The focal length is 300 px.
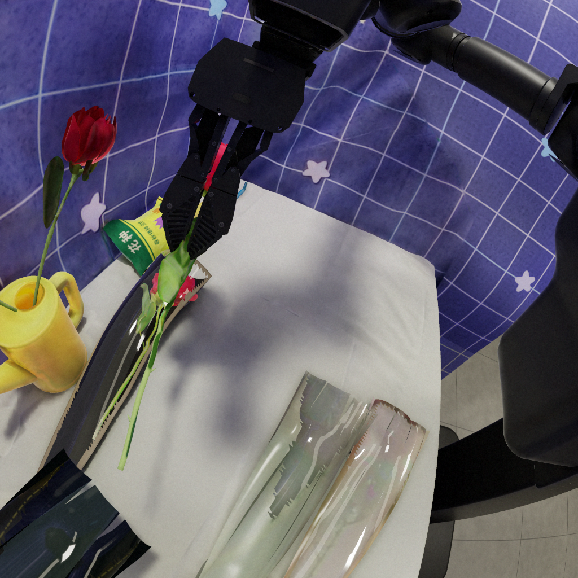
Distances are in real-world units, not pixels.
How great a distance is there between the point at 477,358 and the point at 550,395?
172.5 centimetres

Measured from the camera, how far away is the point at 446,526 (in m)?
0.616

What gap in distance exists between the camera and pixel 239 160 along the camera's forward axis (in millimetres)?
222

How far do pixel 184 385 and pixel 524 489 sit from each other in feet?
1.754

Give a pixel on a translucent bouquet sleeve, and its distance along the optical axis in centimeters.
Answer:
(293, 483), 29.1 centimeters

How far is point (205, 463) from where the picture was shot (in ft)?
0.962

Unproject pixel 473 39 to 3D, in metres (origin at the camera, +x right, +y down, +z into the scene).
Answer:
(0.278, -0.374, 0.275)

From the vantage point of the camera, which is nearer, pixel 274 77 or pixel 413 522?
pixel 274 77

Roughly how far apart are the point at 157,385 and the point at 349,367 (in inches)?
10.88

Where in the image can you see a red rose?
(170,286)

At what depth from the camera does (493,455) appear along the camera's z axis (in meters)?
0.382

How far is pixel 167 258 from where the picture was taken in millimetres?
233

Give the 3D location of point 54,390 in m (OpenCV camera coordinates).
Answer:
(-0.293, 0.127, 0.278)

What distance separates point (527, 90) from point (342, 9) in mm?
377

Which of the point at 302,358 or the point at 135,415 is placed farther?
the point at 302,358

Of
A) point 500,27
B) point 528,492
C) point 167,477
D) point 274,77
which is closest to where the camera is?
point 274,77

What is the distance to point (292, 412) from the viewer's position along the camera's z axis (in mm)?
350

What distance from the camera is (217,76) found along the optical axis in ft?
0.542

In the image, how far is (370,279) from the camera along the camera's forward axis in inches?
23.35
